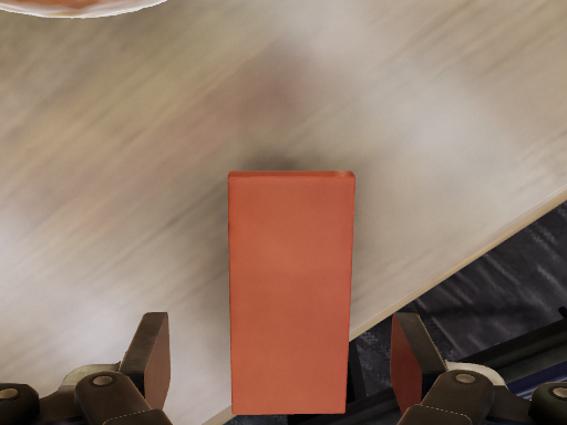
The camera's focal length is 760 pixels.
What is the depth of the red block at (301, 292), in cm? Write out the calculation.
Real span ≈ 3.6 cm
Edge pixels: (229, 292), (351, 292)
Span in the image = 351 - 229 = 122 px
Distance = focal length × real span / span in the image = 760 × 3.6 / 122 = 22.4 cm
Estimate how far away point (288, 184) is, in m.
0.21
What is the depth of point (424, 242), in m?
0.26
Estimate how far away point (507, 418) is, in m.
0.15
